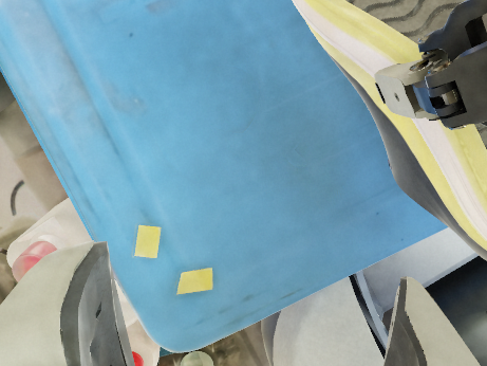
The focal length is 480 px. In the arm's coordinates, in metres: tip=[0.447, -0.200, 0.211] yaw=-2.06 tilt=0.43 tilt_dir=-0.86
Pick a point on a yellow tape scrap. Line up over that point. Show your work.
Yellow tape scrap: pixel (201, 278)
Spot straight below the gripper: (213, 162)
Offset right in the picture ≈ -0.012 m
Offset up in the picture ≈ -0.089 m
Picture right, in the arm's axes = (cos(yaw), sin(yaw)) = (cos(-2.06), sin(-2.06)) = (-0.470, -0.883)
Picture up, in the arm's axes = (-sin(yaw), cos(yaw)) = (0.883, -0.470)
Move = offset right * picture right + offset up * picture up = -0.012 * (-0.470, -0.883) + (-0.089) * (0.883, -0.470) = (-0.073, 0.052) m
New position = tip + move = (0.447, -0.200) + (-0.073, 0.052) = (0.374, -0.148) m
Distance to move = sqrt((-0.073)^2 + 0.052^2) = 0.090 m
Lined up before moving (within 0.02 m)? 0.090 >= 0.02, so no
